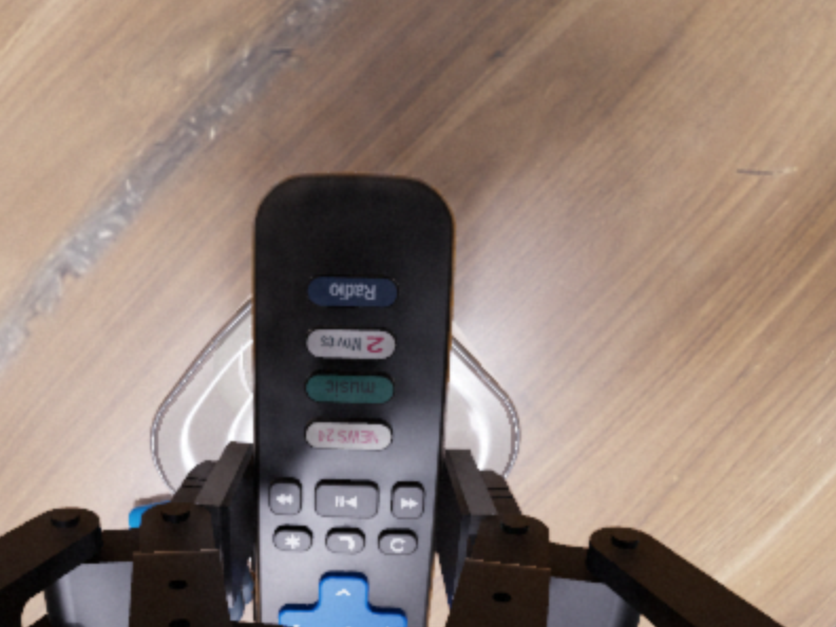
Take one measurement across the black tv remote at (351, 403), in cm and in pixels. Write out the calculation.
Physical size ≈ 4.0 cm
Edge pixels: (251, 403), (447, 403)
Apparent size = 447 - 251 = 196 px
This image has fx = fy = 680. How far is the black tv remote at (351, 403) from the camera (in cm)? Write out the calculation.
Depth = focal length × physical size / apparent size = 680 × 4.0 / 196 = 13.9 cm
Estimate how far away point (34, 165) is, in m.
0.29
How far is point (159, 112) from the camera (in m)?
0.29
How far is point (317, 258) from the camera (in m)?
0.13
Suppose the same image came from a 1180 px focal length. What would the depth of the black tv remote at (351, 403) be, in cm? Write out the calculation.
Depth = focal length × physical size / apparent size = 1180 × 4.0 / 196 = 24.1 cm
